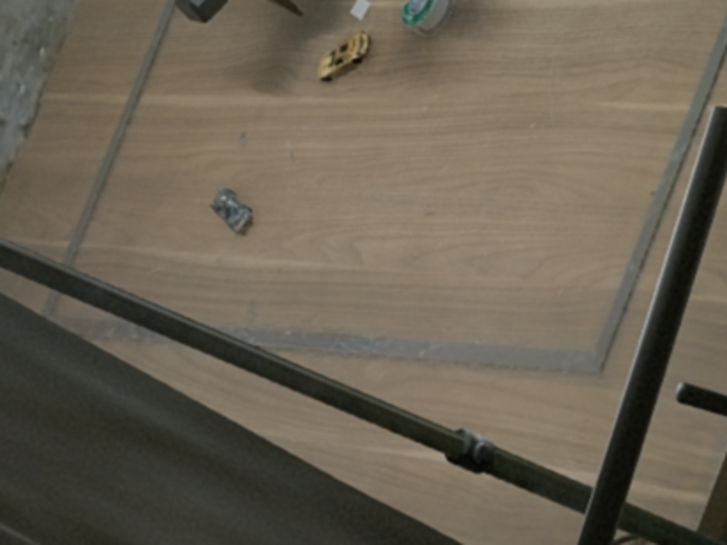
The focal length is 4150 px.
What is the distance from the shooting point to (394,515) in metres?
3.04

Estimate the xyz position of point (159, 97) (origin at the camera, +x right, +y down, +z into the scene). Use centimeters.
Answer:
(-21.8, -18.7, 442.9)

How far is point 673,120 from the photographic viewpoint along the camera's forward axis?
3612 millimetres

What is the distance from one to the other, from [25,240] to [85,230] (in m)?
0.13

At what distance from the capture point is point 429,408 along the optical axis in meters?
3.74

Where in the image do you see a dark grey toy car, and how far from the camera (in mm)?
[230, 205], 4167 mm

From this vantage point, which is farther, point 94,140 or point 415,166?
point 94,140

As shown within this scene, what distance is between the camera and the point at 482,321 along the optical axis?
372.5 centimetres

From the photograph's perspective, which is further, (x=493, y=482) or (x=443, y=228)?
(x=443, y=228)

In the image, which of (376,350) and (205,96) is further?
(205,96)

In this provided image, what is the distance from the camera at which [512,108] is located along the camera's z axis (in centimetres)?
383.7

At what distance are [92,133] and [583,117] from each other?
93.3 cm

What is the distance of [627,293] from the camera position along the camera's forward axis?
3.55 m

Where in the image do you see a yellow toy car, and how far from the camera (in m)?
(343, 59), 4.106 m

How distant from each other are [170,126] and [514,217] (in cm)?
72.1

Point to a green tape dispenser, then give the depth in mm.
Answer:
(431, 0), 3996 mm

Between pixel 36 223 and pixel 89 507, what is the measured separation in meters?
1.13

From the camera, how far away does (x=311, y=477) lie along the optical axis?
3.01 m

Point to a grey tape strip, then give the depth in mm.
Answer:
[371,343], 3860 mm

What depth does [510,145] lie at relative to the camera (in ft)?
12.51

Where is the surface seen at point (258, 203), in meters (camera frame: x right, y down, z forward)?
(-0.105, -0.069, 4.154)
